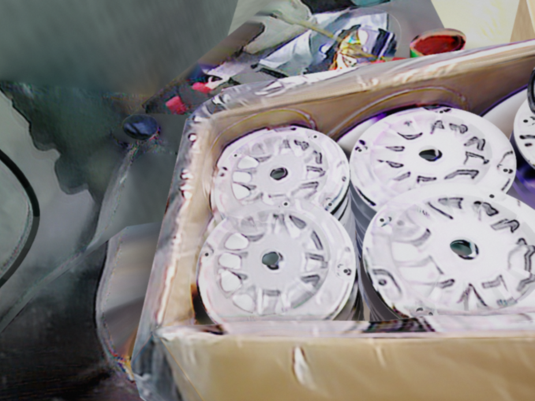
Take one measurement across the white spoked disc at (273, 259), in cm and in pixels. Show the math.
True size ≈ 13.8 cm
Opposite edges: (197, 262), (356, 257)
Size in pixels = √((356 − 197)² + (262 − 257)²) = 159 px
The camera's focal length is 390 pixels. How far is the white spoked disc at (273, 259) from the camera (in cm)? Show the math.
Distance = focal length × true size / size in pixels = 390 × 13.8 / 159 = 33.8 cm
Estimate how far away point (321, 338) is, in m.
0.260
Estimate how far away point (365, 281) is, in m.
0.320
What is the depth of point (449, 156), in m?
0.344
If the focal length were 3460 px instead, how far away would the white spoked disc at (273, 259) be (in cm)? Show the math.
Distance = focal length × true size / size in pixels = 3460 × 13.8 / 159 = 300.3 cm
